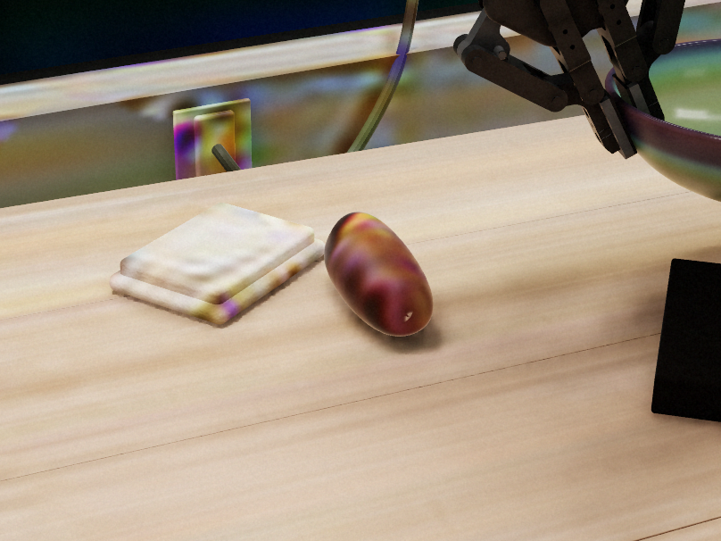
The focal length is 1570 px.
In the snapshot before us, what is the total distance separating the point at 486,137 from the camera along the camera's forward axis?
1108 mm

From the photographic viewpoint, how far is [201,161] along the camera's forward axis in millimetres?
1264

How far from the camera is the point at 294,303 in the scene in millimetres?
884

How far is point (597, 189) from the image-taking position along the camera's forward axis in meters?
1.029

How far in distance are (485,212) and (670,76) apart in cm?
16.1

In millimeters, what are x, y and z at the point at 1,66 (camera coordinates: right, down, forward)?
(-302, -171, 1320)

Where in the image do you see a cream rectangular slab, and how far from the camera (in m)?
[213, 270], 0.875 m

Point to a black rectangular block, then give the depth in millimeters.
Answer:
(717, 341), 805 millimeters

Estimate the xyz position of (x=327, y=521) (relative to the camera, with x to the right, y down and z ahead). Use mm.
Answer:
(-15, 112, 702)

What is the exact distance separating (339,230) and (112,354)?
146 mm

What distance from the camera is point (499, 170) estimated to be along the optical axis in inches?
41.56

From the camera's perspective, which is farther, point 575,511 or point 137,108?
point 137,108

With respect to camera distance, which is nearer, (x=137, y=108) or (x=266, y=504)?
(x=266, y=504)

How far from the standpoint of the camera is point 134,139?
123.8 centimetres

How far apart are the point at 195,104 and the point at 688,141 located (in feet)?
1.898

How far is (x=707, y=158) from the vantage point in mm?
753

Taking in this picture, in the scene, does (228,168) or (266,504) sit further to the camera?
(228,168)

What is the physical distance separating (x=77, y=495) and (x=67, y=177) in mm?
545

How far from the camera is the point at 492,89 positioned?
1.383m
